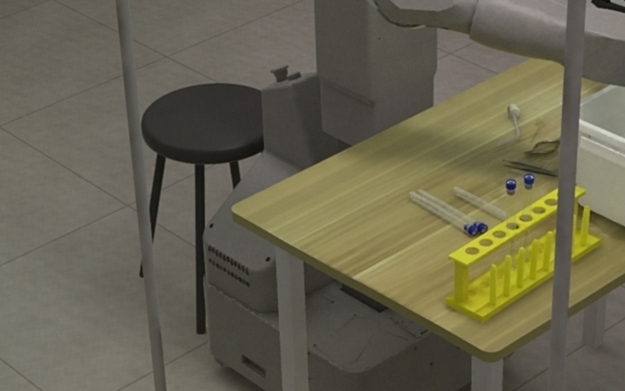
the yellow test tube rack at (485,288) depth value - 2.59 metres.
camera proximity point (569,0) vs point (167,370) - Point (569,0).
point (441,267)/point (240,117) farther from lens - Point (240,117).
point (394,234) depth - 2.75 metres.
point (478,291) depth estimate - 2.58 metres.
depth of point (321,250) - 2.72 metres.
